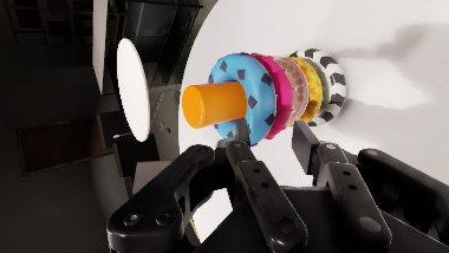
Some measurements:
Move the end effector until it points at the blue ring at pixel (256, 83) — how far in each direction, sideways and vertical (cm)? Just the number. Positive means right and up.
Answer: +0, +2
Gripper-to-surface at (381, 40) alignment offset, please. In cm, please. Just the number. Positive means right and up.
Answer: +14, +5
Quick one: lateral offset from the jaws to the surface at (368, 110) (cm)? Just the number. Use signs: + is right.
Answer: +14
How far ahead of your fingertips is the blue ring at pixel (256, 83), counting only the way the gripper faces (cm)? Just the number.
Answer: 5
Along the approach vector, what's the offset from the TCP to the surface at (381, 40) (cm)? Just the number.
Answer: 11
